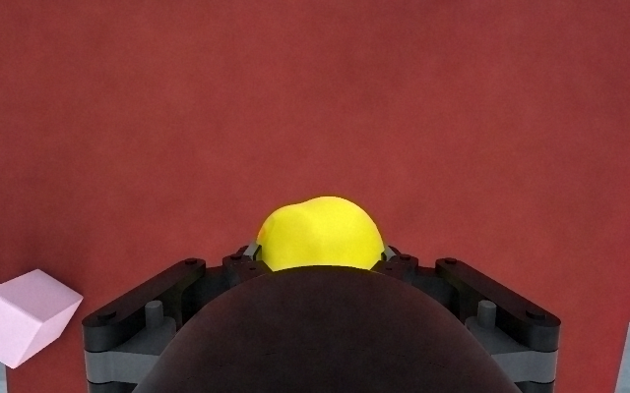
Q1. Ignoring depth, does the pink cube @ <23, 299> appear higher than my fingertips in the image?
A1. no

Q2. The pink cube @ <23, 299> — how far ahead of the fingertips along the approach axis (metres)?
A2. 0.075

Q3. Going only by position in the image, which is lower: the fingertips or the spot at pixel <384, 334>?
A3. the spot at pixel <384, 334>

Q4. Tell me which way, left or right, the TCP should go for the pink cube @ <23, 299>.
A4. left

